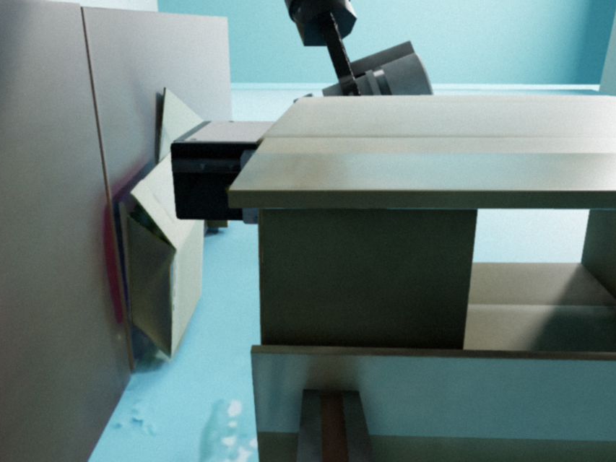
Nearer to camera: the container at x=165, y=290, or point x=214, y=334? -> The container at x=165, y=290.
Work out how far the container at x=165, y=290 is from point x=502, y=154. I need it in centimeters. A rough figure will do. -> Around 58 cm.
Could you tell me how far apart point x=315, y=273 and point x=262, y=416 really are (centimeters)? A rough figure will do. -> Around 4 cm.
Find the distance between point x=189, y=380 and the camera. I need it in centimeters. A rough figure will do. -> Around 64 cm.
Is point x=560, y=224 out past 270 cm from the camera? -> No.
